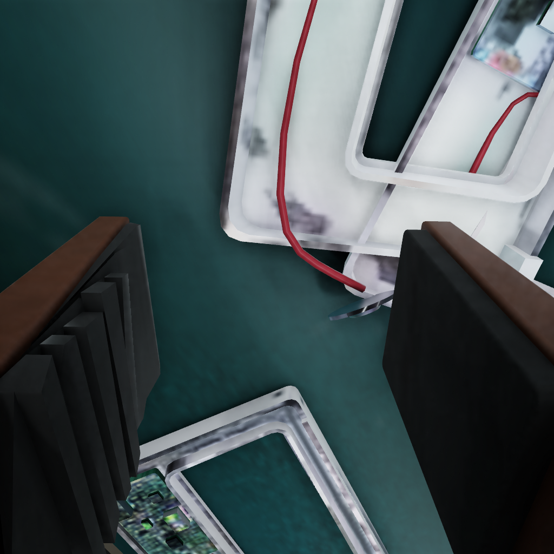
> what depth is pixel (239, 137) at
~7.8 centimetres
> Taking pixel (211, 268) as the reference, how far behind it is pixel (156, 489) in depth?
~2.1 centimetres
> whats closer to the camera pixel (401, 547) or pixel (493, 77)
Pixel (493, 77)
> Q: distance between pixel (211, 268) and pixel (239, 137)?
~3.1 centimetres
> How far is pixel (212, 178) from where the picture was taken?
~8.9 centimetres
